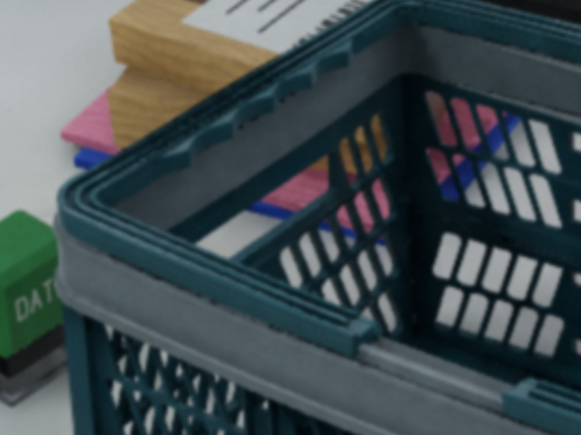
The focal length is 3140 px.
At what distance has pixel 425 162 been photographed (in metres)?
1.21

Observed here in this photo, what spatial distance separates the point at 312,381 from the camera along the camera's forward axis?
3.291 feet

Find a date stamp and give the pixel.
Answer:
[25, 316]

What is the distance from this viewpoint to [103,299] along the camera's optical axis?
1.04 metres

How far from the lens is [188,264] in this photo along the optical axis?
101.2 centimetres

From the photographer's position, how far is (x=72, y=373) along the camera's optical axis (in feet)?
3.53

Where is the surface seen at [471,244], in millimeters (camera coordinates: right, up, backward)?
(76, -11, -1319)

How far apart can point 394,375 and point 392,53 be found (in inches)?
8.67

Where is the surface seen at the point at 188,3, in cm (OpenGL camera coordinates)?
(-4.4, 9.3, -137.0)

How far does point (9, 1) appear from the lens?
1.50m

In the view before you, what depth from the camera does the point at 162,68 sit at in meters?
1.36

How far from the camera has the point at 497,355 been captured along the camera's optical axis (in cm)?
124.7
